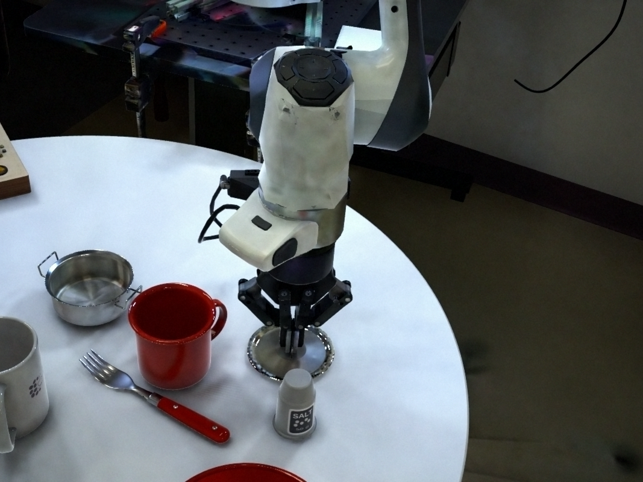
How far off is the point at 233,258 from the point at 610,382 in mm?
1220

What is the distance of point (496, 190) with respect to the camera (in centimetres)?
260.2

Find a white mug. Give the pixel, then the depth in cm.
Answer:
(5, 410), 83.6 cm

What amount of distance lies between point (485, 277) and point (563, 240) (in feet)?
0.98

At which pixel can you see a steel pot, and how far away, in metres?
[102,298], 1.070 metres

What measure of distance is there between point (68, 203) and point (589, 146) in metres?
1.61

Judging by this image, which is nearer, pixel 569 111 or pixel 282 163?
pixel 282 163

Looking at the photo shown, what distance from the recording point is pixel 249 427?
3.073ft

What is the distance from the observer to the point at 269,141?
2.678 feet

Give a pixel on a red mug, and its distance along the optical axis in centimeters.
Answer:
(184, 327), 101.3 centimeters

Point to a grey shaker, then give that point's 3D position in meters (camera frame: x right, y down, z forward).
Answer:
[299, 415], at (-0.023, 0.177, 0.906)

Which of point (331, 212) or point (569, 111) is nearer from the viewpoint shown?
point (331, 212)

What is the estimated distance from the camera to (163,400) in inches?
37.11

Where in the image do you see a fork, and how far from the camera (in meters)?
(174, 410), 0.934 meters

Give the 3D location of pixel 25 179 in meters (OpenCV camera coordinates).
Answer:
(-0.397, -0.082, 1.205)

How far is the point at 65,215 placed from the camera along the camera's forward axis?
3.903ft

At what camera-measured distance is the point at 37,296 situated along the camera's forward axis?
1.07 m

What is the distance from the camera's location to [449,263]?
2326 mm

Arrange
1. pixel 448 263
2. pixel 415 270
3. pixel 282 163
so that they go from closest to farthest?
pixel 282 163, pixel 415 270, pixel 448 263

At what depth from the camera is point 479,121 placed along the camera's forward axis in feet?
8.27

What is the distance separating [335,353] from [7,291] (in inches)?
15.65

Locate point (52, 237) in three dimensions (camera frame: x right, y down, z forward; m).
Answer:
(-0.345, -0.005, 1.153)
